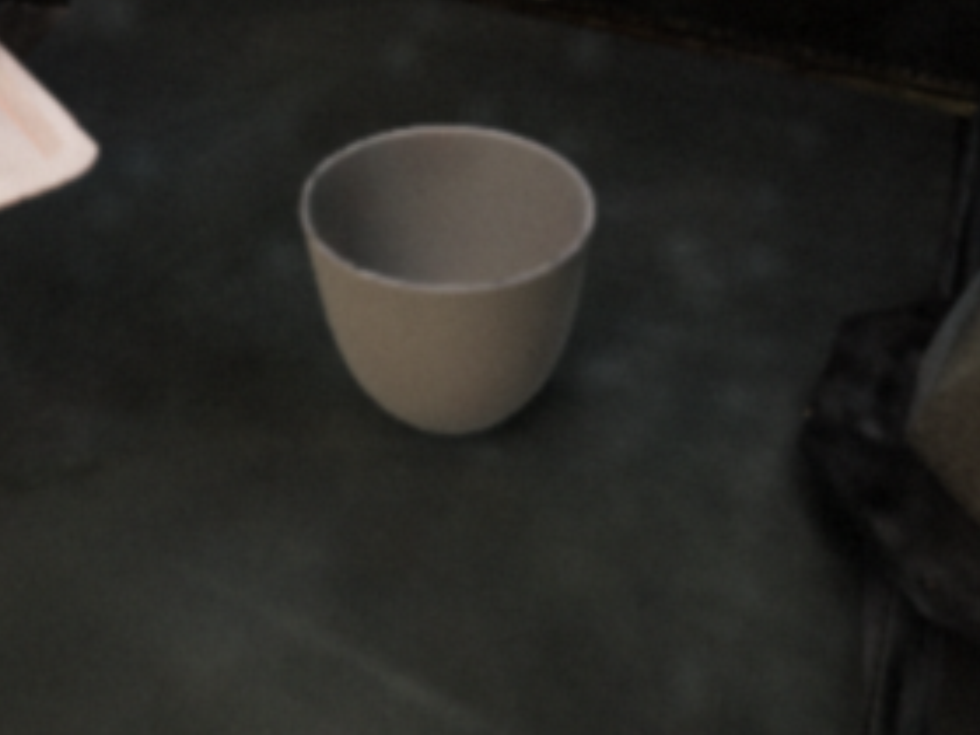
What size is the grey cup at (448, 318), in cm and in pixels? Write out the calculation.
Real size: about 14.6 cm
Edges: (448, 126), (448, 433)
Size in pixels = 433 - 126 = 307 px
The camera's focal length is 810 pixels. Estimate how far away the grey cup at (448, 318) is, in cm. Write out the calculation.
Depth = focal length * real size / size in pixels = 810 * 14.6 / 307 = 38.5 cm
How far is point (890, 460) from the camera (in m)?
0.331
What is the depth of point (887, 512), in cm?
31.2
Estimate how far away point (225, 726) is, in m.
0.290
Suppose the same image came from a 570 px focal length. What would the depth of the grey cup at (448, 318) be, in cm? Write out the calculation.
Depth = focal length * real size / size in pixels = 570 * 14.6 / 307 = 27.1 cm
